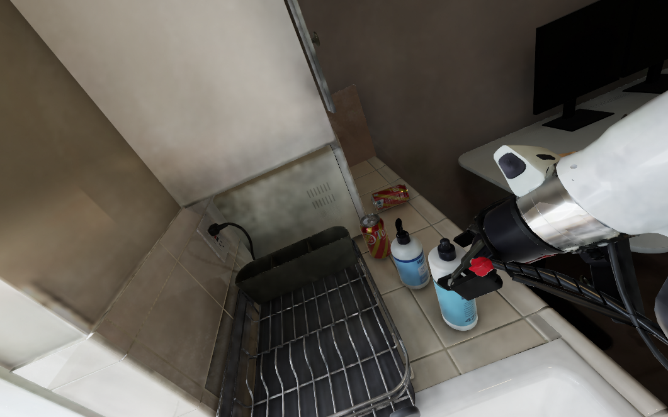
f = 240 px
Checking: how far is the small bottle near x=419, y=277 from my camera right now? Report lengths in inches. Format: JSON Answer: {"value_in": 22}
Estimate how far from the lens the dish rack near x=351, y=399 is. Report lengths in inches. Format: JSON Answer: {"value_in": 17}
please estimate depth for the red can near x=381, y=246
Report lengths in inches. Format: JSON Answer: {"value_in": 26}
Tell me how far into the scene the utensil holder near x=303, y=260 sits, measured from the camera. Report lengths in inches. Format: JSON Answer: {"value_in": 23}
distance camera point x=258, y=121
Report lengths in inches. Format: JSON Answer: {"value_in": 19}
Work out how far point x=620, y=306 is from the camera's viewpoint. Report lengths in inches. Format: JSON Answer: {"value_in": 9}
